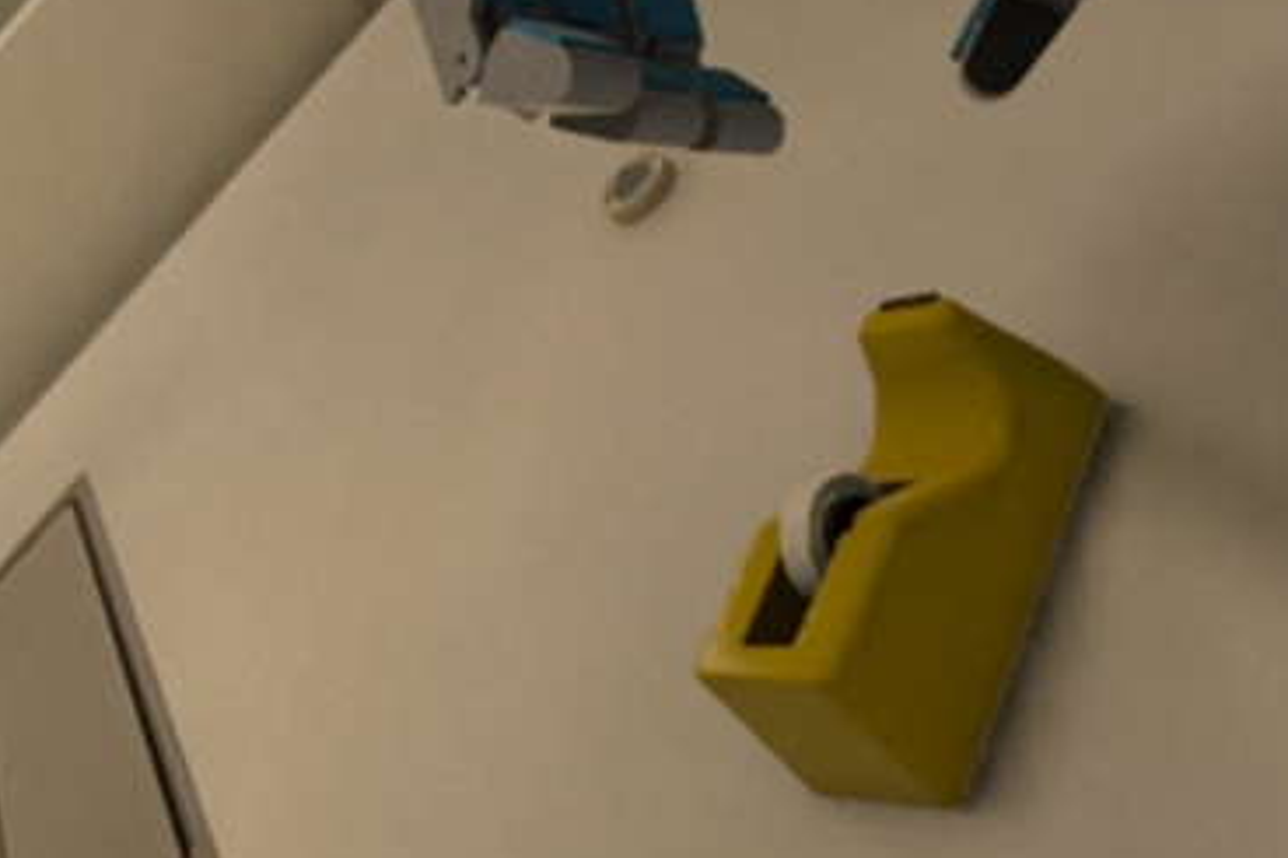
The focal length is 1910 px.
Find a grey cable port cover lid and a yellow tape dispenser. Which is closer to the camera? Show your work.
Grey cable port cover lid: at (68, 807), depth ~ 98.0 cm
Yellow tape dispenser: at (925, 674), depth ~ 54.4 cm
Depths: 54.4 < 98.0
Closer to the camera: yellow tape dispenser
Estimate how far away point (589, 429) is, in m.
0.836
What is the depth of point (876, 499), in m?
0.580
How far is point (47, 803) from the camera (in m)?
1.001
